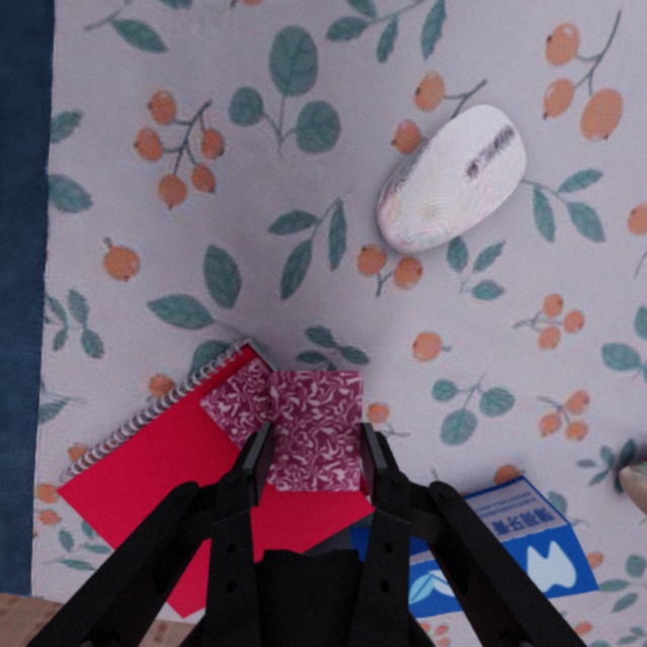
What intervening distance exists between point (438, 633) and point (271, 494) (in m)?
0.273

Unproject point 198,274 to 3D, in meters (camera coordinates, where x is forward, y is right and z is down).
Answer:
(0.156, -0.093, -0.037)

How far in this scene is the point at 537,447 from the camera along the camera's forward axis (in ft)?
0.625

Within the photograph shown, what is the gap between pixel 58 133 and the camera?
0.450ft

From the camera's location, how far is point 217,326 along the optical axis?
0.163 metres

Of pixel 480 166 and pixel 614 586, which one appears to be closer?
pixel 480 166

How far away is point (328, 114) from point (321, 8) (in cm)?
5.5

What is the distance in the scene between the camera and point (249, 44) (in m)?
0.130

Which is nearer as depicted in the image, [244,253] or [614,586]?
[244,253]

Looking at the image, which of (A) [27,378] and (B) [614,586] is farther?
(B) [614,586]

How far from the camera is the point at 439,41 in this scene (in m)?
0.131

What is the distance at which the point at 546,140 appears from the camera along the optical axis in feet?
0.468

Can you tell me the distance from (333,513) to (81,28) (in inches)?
14.71

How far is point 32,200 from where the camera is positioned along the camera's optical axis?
146 mm

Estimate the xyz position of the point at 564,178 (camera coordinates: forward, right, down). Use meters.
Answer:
(0.147, 0.171, -0.103)

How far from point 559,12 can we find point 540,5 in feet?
0.044

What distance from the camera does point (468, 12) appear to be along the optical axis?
128mm
